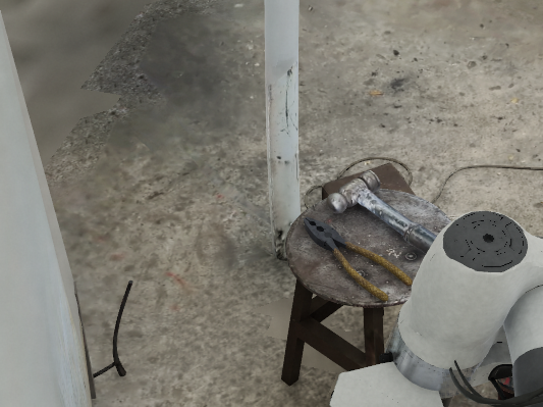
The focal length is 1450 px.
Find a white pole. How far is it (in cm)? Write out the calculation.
Location: (283, 61)
Endpoints: (266, 130), (298, 129)
Size in pixels = sqrt((298 - 266)^2 + (130 - 129)^2) = 32 px
True size ≈ 4.9 cm
Distance = focal length * true size / size in pixels = 1450 * 4.9 / 32 = 222.0 cm
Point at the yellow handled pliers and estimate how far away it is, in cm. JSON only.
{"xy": [325, 239], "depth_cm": 197.8}
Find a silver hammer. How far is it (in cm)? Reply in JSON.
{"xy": [361, 190], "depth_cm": 202.9}
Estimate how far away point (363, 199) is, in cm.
202.2
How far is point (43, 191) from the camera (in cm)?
185.7
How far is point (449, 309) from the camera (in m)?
1.241
